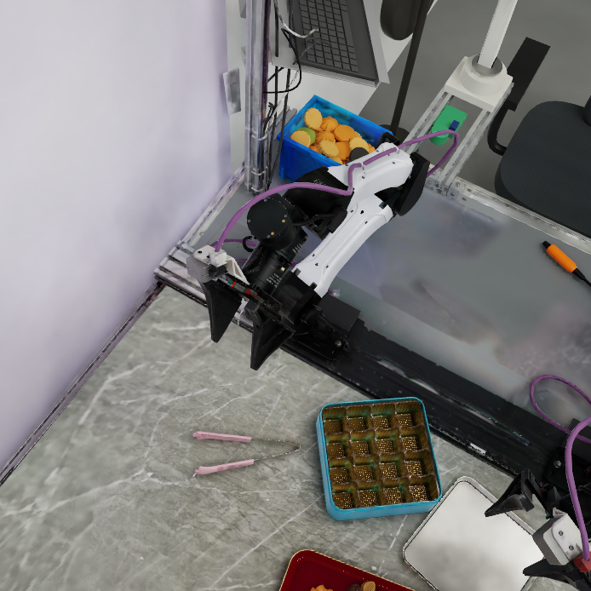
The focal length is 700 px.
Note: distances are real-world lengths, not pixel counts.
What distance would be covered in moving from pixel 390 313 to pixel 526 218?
0.410m

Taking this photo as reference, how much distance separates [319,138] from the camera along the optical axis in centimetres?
146.5

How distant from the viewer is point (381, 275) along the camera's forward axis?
1408 millimetres

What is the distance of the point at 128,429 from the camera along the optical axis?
1212 mm

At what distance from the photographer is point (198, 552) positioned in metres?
1.115

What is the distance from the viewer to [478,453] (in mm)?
1225

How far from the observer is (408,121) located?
2.679 meters

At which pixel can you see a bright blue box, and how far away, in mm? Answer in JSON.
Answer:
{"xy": [341, 513], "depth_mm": 1115}

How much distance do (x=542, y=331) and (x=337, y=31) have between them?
27.25 inches

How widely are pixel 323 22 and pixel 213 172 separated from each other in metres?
0.369

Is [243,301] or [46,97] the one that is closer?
[46,97]

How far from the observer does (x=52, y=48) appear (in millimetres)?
815

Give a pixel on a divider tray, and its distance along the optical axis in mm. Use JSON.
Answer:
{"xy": [366, 450], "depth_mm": 1214}

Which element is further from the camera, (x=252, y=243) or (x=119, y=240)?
(x=252, y=243)

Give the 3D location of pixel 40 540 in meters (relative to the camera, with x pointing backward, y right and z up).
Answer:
(-1.110, -0.405, -0.389)

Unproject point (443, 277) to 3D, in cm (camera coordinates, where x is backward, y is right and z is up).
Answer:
(-141.8, 30.0, 3.7)

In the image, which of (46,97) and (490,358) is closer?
(46,97)

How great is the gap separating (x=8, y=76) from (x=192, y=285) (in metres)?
0.661

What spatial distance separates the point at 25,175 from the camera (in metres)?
0.875
